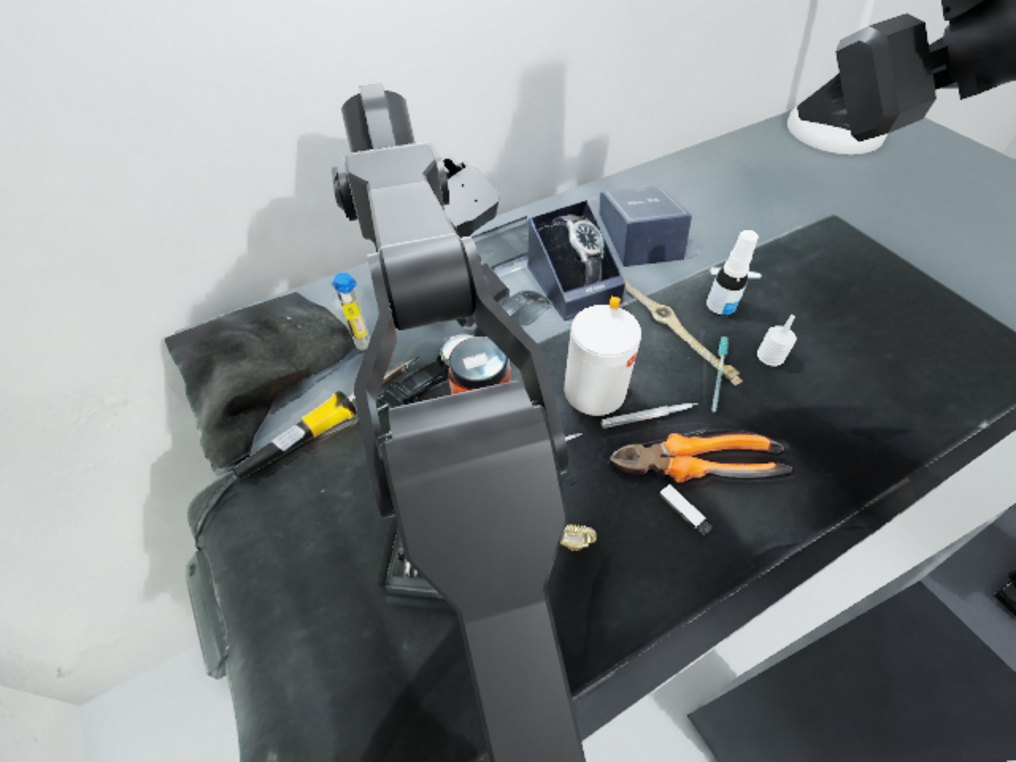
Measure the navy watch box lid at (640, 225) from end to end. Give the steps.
True span ~ 11.4 cm
Edges: (606, 230), (691, 219)
Apparent span = sqrt((691 - 606)**2 + (230 - 219)**2) = 86 px
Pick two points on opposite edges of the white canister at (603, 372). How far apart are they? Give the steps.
True span ~ 6.0 cm
Edges: (567, 367), (629, 376)
Apparent span = sqrt((629 - 567)**2 + (376 - 367)**2) = 63 px
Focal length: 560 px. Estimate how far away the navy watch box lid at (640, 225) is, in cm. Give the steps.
Distance from the camera = focal length * true span / apparent span = 560 * 11.4 / 86 = 74.2 cm
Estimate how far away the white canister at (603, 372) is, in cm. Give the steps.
Distance from the camera = focal length * true span / apparent span = 560 * 6.0 / 63 = 53.3 cm
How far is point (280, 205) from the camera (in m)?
0.621
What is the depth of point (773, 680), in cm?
75.0
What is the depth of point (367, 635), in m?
0.442
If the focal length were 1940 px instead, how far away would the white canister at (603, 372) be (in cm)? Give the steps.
Distance from the camera = focal length * true span / apparent span = 1940 * 6.0 / 63 = 184.8 cm
